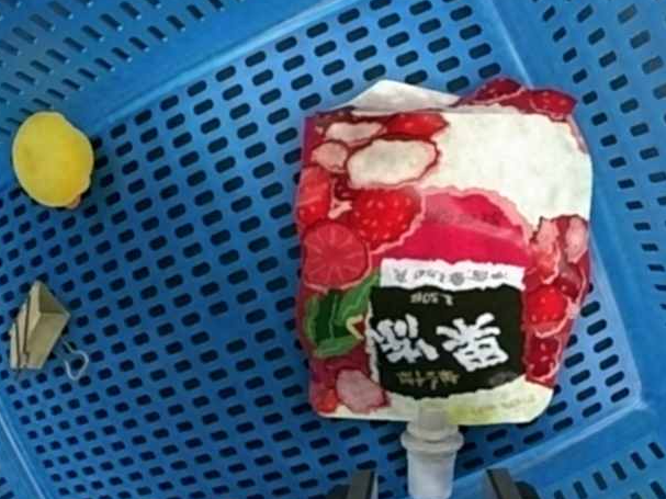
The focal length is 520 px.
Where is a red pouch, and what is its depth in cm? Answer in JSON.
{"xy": [469, 247], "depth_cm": 14.2}
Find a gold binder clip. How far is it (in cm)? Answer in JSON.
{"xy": [24, 352], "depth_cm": 14.2}
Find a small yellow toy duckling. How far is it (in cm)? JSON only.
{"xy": [40, 161], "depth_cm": 13.9}
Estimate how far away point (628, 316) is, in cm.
16.5
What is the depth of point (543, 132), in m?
0.142
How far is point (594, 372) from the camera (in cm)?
16.5
